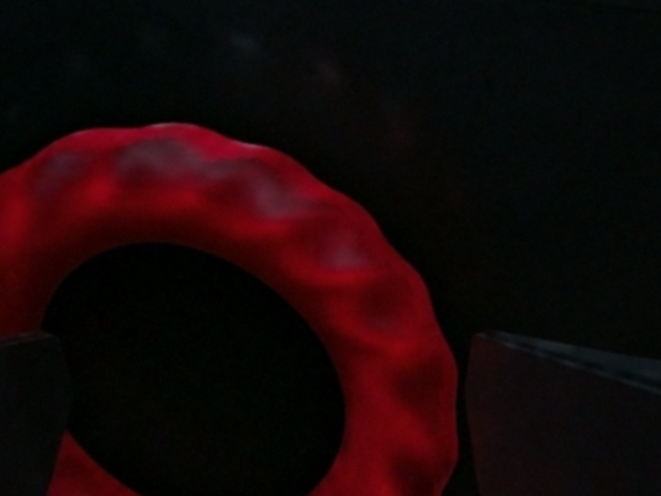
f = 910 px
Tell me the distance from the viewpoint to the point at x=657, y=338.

14.0 centimetres.

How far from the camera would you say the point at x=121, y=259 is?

14.1 centimetres.

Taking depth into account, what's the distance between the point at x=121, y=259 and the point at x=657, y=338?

8.3 centimetres.

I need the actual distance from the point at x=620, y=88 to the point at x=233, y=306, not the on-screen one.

6.6 centimetres.

